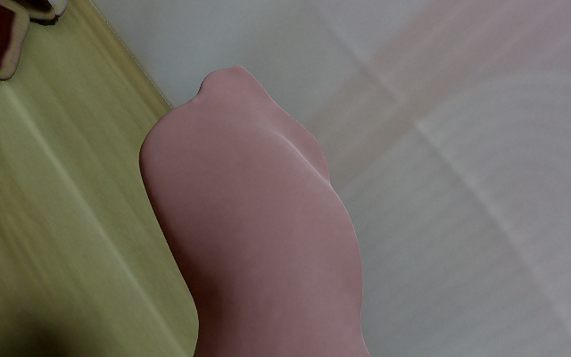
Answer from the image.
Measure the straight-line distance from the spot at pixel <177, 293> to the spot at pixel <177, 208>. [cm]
17.8
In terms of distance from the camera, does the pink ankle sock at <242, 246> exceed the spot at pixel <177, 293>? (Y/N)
N
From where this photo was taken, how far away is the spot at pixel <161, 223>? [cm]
12.1
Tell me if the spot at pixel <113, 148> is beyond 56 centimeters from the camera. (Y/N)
N
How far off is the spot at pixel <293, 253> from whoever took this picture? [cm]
11.4
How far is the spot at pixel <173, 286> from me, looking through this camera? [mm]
289
